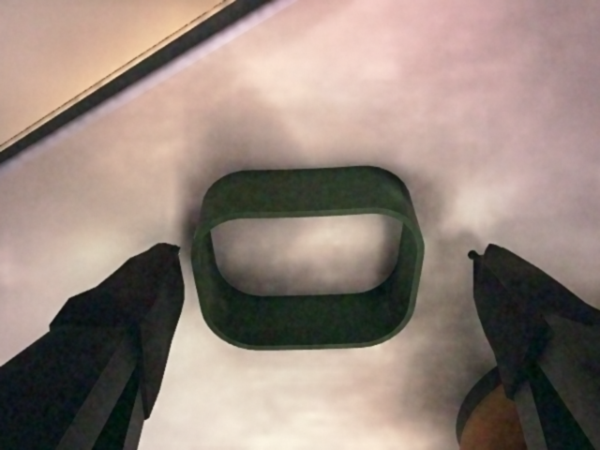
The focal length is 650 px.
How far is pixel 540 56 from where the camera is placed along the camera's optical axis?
128 mm

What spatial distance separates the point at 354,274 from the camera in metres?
0.156

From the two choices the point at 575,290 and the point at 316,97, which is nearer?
the point at 316,97

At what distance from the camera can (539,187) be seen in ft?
0.472

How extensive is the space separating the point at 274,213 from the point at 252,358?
0.059 meters

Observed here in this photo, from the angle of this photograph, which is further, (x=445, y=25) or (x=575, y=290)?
(x=575, y=290)

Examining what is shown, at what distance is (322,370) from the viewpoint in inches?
6.82

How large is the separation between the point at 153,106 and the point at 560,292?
8.7 centimetres

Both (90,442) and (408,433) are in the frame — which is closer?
(90,442)

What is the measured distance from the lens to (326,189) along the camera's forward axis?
132 millimetres

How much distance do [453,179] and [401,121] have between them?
0.73 inches

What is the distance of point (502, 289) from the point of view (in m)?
0.122

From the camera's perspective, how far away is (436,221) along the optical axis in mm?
148

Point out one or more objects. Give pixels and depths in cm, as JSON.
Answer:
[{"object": "dark green band", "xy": [312, 322], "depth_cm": 15.0}]

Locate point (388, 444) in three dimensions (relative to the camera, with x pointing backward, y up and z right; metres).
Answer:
(-0.189, -0.064, 0.026)

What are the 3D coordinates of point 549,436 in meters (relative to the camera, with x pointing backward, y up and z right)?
(-0.114, -0.037, 0.044)

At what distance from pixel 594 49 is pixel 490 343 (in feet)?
0.204

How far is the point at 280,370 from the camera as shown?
0.568 feet
